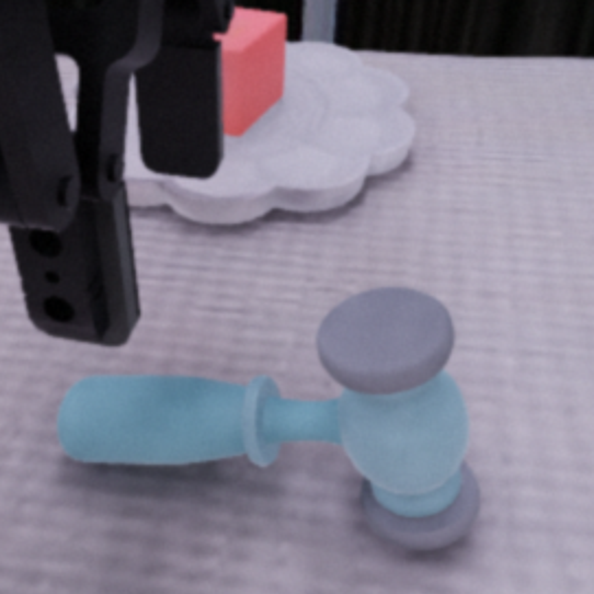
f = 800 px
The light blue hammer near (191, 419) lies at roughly 8.9 inches from the camera.
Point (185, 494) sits 9.7 inches from the camera.
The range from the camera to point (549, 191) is 15.1 inches.
